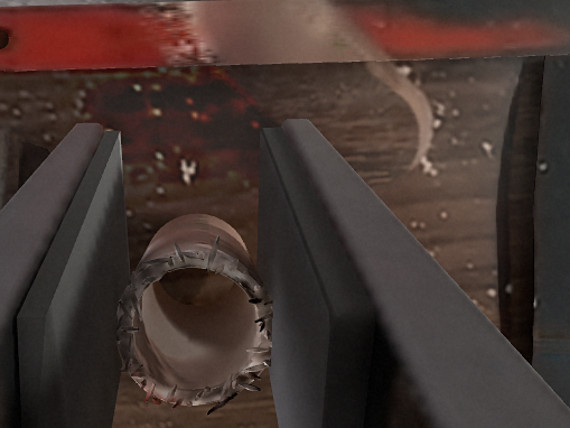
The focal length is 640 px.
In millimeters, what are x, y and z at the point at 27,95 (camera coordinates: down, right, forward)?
(-24, -51, 123)

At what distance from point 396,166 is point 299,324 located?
0.082 m

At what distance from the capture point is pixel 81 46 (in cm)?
12.1

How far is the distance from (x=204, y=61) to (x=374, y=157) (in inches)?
1.55

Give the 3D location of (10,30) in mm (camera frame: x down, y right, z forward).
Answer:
(-35, -52, 119)

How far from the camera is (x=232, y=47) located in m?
0.125

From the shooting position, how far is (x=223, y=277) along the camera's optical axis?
0.132 m

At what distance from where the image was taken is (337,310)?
4.5 cm

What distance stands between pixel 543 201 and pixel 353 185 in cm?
8.1

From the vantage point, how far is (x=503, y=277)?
140mm

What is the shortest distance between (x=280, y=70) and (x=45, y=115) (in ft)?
0.157

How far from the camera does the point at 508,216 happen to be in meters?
0.139

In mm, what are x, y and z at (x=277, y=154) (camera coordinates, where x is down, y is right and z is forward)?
(-7, -1, 79)

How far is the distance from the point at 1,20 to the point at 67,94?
0.059 ft

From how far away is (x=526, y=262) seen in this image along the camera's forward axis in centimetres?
14.1

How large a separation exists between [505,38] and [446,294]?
3.93 inches

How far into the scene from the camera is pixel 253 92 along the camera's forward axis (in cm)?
12.9

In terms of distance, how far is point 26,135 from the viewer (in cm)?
12.4
